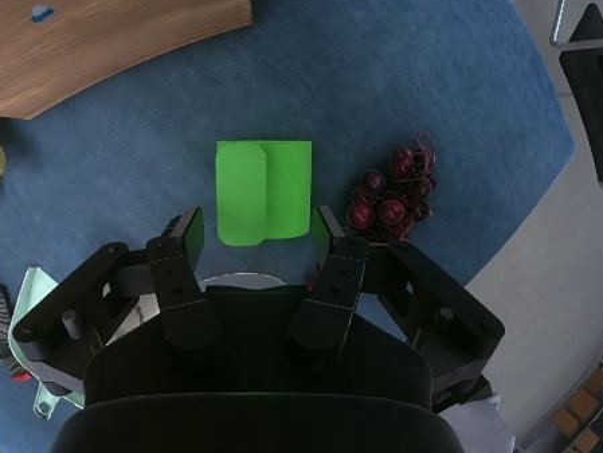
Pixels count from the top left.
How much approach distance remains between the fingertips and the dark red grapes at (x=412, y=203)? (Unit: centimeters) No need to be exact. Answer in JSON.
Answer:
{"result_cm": 5}
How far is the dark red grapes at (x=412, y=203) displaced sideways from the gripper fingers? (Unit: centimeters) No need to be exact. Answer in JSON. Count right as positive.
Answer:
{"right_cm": 11}
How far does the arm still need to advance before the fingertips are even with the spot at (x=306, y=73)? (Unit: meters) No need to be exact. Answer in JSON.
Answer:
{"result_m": 0.09}
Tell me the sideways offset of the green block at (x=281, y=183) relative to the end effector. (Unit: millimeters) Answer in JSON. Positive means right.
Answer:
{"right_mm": 14}
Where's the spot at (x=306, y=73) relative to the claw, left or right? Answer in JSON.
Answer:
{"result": "right"}
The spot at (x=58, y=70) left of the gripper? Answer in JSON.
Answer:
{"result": true}
